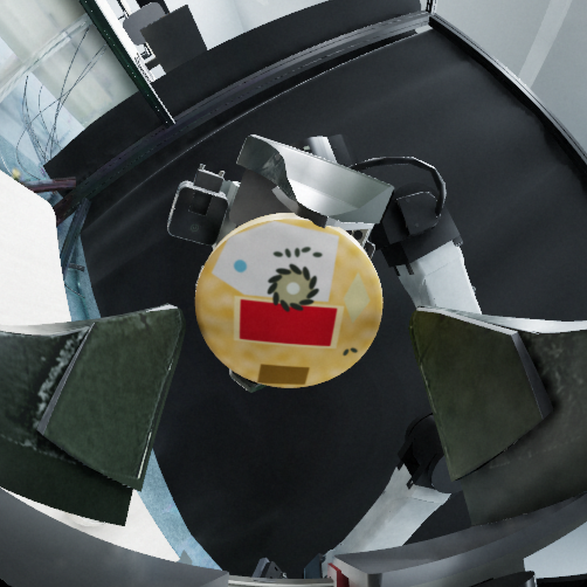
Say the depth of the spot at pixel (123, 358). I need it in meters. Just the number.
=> 0.072
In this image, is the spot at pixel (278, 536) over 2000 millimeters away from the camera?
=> no
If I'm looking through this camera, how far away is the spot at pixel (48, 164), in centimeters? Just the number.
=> 102.7
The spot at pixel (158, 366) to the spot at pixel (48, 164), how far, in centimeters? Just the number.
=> 154.0
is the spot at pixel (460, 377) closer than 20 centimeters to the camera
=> yes
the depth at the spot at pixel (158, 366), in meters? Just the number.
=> 0.093
